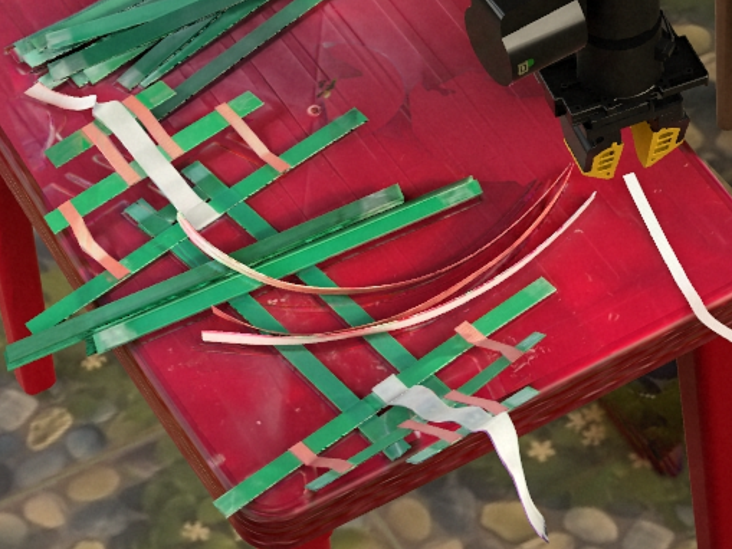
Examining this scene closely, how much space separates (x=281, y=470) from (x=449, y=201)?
25.8cm

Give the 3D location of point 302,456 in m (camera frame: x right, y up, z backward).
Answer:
(-0.043, -0.123, -2.519)

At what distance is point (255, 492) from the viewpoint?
250.3 cm

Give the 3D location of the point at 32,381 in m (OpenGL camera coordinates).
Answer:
(-0.287, -0.092, -3.204)

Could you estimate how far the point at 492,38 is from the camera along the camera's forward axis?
7.768 ft

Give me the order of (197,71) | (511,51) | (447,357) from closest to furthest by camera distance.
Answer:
1. (511,51)
2. (447,357)
3. (197,71)

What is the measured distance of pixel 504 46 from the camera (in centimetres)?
235.7

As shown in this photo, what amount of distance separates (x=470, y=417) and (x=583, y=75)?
0.780 feet

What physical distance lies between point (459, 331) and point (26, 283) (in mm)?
635

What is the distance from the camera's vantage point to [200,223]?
2662mm

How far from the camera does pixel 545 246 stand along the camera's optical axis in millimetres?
2625

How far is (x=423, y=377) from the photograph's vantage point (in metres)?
2.56

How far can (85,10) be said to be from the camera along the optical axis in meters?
2.81

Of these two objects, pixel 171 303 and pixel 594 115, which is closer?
pixel 594 115

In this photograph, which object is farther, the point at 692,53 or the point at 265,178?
the point at 265,178

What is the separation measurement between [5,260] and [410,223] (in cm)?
54.2

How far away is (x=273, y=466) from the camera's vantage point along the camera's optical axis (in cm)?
251.6
